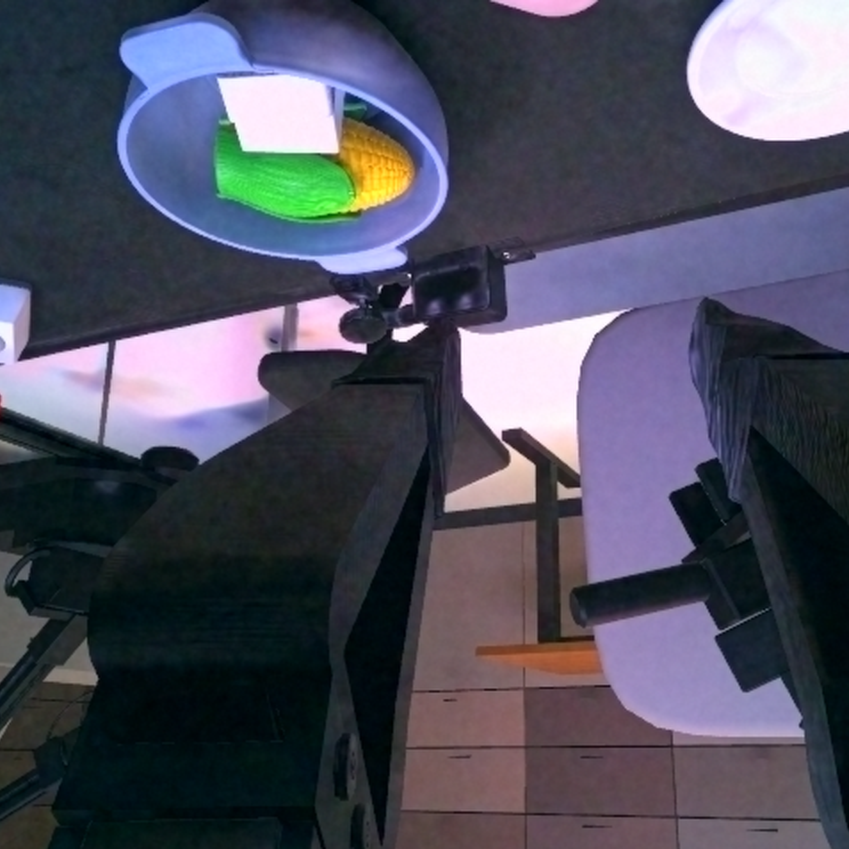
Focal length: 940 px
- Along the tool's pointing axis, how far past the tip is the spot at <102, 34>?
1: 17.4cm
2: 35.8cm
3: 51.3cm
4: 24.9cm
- 4
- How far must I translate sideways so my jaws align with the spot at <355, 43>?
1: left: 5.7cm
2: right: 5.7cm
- 1
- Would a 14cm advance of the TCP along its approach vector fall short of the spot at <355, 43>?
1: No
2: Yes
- 2
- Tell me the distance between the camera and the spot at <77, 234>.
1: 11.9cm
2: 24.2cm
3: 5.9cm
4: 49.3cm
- 4
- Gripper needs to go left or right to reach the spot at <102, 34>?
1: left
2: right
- 1
